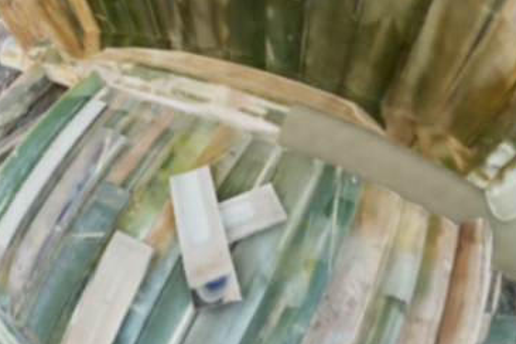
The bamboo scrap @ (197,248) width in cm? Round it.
5

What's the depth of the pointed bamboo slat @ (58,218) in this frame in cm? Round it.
28

